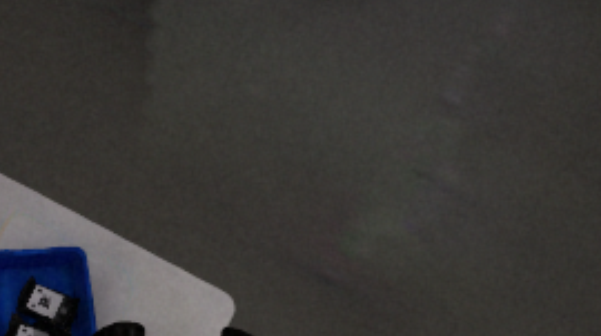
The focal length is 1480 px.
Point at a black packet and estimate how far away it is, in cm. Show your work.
Position in the image: (58, 312)
Opposite edges: (20, 293), (77, 313)
Size in pixels = √((77 - 20)² + (313 - 293)²) = 60 px
True size ≈ 12.8 cm
Depth = focal length · true size / size in pixels = 1480 · 12.8 / 60 = 315.7 cm
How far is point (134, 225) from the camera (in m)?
4.04
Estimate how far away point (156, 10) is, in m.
4.15
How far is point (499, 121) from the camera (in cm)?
432.5
